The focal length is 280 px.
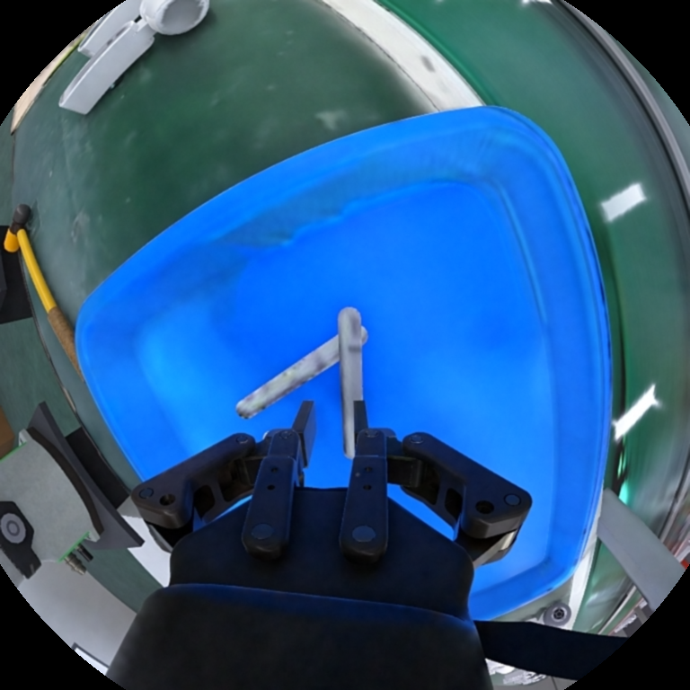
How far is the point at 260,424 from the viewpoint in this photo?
7.03 inches

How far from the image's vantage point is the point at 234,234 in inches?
5.06

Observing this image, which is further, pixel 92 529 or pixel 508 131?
pixel 92 529

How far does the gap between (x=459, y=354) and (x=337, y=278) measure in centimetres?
8.7

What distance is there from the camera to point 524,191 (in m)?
0.126

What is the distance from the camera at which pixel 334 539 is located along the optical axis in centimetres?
6.3

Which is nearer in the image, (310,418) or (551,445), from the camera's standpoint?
(310,418)

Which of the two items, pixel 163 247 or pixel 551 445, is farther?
pixel 551 445

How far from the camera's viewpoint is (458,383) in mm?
167

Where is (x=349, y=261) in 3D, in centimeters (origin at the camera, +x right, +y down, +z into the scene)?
(0.2, -4.7, 15.4)

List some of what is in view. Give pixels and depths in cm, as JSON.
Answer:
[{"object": "grey strip", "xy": [352, 356], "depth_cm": 16.0}, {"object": "hammer", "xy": [48, 304], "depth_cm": 15.4}]

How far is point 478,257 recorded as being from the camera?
0.492 ft

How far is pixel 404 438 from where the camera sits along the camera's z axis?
10.9cm

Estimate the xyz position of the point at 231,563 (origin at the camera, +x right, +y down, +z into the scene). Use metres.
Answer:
(-0.029, 0.056, 0.052)

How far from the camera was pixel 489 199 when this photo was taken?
0.142m

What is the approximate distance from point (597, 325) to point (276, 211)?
0.625 feet

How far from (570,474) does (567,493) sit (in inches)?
1.07

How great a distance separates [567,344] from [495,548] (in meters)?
0.143
